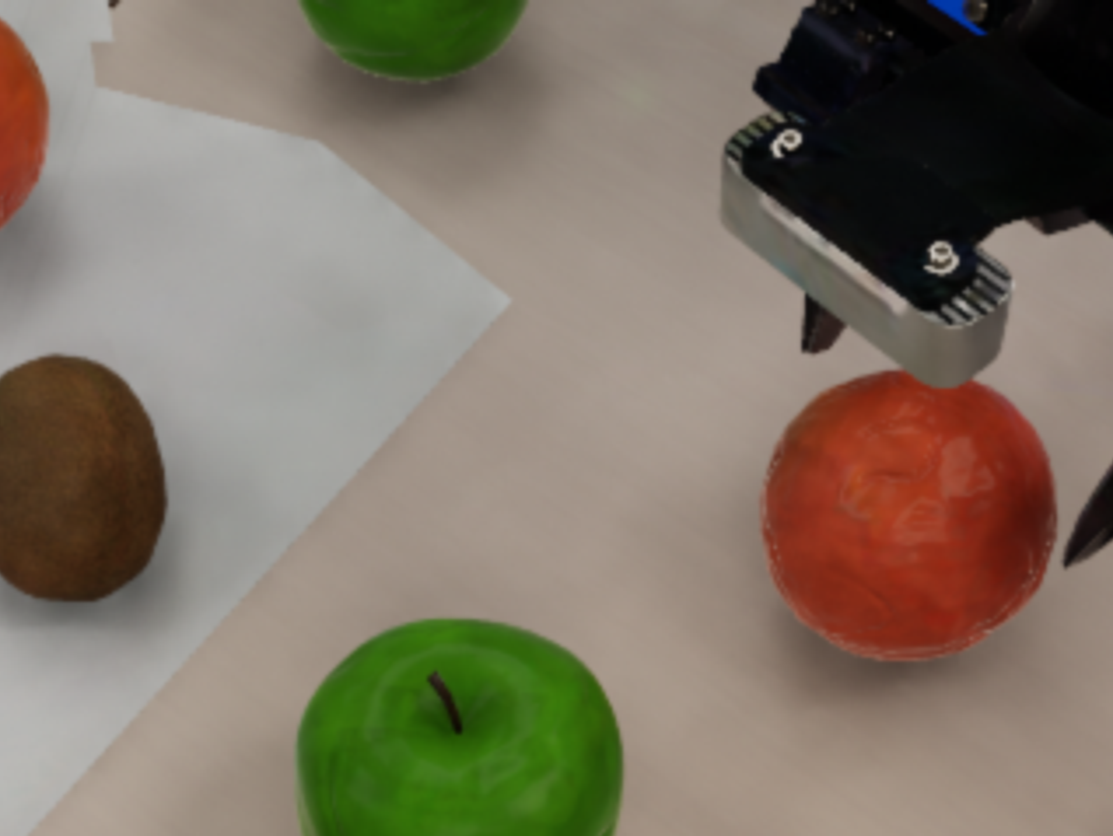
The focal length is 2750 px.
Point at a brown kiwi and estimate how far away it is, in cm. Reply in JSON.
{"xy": [71, 536], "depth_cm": 73.0}
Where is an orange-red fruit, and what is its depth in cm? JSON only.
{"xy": [887, 522], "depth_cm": 68.7}
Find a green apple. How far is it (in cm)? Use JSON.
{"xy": [393, 771], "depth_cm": 64.5}
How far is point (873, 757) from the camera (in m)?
0.723
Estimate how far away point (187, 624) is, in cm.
75.9
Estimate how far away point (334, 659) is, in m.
0.751
